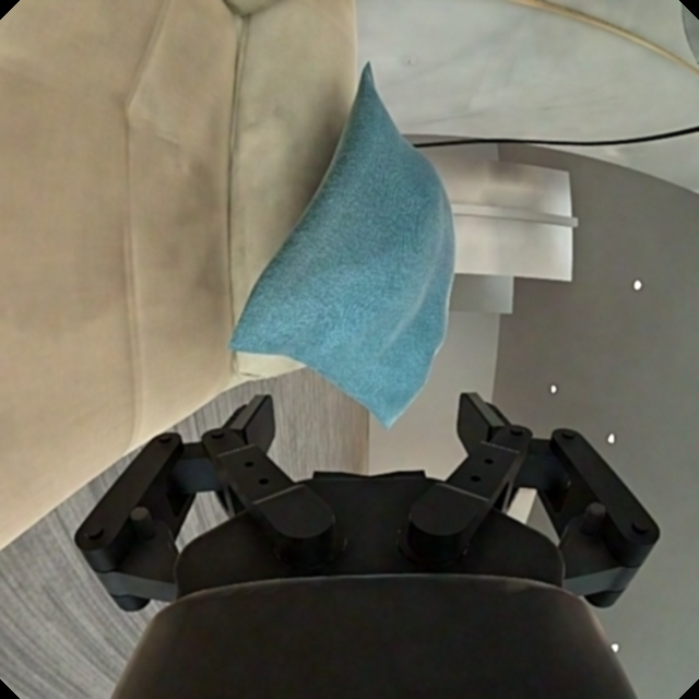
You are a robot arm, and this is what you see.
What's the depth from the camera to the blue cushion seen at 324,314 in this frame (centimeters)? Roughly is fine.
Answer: 30 cm.
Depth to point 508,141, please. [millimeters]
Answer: 1050 mm.
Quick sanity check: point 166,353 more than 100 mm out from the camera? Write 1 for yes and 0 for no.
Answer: 1
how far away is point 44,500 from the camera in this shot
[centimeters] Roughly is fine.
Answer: 14 cm.
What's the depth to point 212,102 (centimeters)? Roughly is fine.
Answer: 28 cm.
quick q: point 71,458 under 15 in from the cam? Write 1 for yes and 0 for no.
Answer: 1
